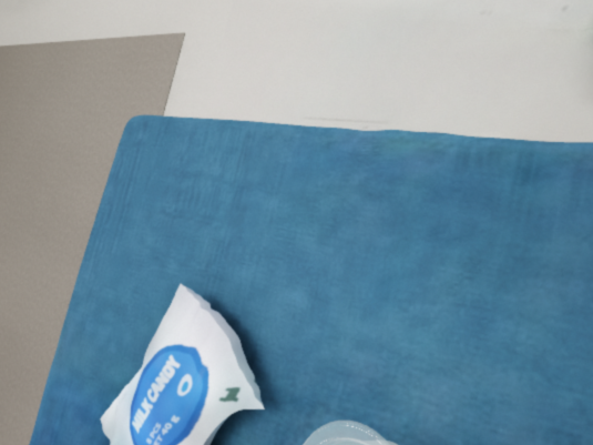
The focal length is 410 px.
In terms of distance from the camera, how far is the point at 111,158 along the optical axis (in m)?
1.473

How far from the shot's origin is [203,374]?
0.233 meters

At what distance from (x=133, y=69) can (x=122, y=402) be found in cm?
148.0

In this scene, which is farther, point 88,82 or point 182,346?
point 88,82

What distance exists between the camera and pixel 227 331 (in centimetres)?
23.4

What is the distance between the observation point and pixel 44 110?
5.641 feet

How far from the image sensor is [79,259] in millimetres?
1445

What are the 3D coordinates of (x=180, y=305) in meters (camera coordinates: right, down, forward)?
(-0.069, 0.050, 0.251)

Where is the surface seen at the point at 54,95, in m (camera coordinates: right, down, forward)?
(-0.951, -0.497, 1.707)

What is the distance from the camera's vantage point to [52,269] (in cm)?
150.0

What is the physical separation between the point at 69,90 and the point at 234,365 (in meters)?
1.771

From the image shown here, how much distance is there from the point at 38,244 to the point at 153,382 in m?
1.570

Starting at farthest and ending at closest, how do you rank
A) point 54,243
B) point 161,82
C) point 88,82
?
1. point 88,82
2. point 54,243
3. point 161,82

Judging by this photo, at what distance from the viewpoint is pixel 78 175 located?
1538 mm

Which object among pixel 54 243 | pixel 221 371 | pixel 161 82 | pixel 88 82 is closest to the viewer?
pixel 221 371

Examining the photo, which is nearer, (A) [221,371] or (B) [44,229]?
(A) [221,371]

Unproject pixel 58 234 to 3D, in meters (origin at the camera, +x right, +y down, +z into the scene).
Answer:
(-0.846, 0.046, 1.524)

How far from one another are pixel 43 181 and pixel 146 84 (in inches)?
22.43

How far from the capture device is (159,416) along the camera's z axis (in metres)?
0.242

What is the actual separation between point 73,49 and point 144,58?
425mm

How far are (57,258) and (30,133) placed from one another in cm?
57.9

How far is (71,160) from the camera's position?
1574 millimetres
